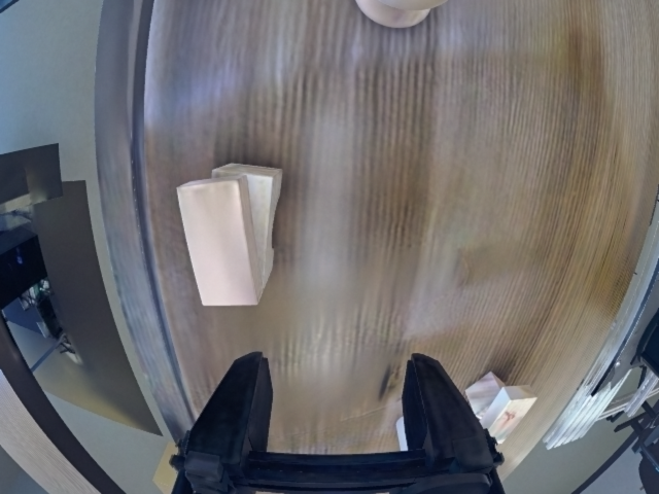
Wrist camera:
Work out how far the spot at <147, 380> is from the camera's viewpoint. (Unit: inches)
8.5 inches.
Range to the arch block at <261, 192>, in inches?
5.3 inches.
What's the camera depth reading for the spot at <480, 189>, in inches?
6.4 inches.
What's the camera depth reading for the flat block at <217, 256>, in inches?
5.1 inches.
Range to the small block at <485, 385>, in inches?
8.2 inches.
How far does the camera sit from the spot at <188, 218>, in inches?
4.9 inches.
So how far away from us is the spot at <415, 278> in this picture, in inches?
7.2 inches.
